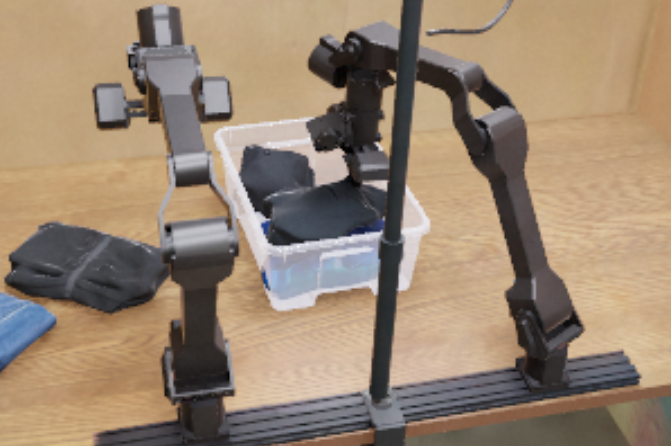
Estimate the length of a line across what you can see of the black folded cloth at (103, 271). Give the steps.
Actual size ≈ 24.1 cm
Opposite edges: (13, 251), (162, 285)
Size in the image = √((162 − 13)² + (285 − 251)²) = 153 px
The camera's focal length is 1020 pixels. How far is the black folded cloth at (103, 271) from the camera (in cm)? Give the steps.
Depth = focal length × actual size / size in the image = 1020 × 24.1 / 153 = 160.7 cm
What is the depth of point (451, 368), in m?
1.553
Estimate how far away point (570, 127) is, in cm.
217.3
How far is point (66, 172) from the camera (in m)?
1.933
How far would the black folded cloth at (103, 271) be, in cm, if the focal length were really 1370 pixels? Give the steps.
Depth = focal length × actual size / size in the image = 1370 × 24.1 / 153 = 215.8 cm
